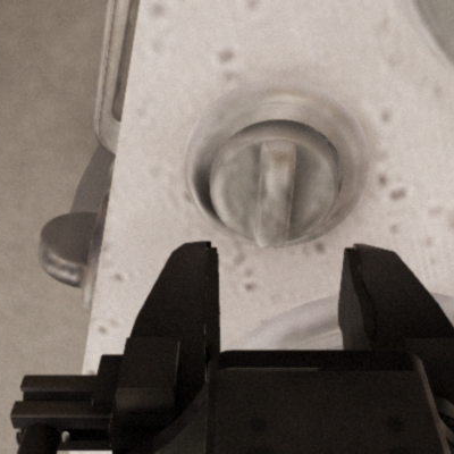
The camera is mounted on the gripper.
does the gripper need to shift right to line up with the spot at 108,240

No

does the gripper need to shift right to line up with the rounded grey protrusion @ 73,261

No

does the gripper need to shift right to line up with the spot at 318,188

Yes

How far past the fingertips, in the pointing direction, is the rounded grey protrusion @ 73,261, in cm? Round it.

8

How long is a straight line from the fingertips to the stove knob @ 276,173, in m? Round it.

0.03

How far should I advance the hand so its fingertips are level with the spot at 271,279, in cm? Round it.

4

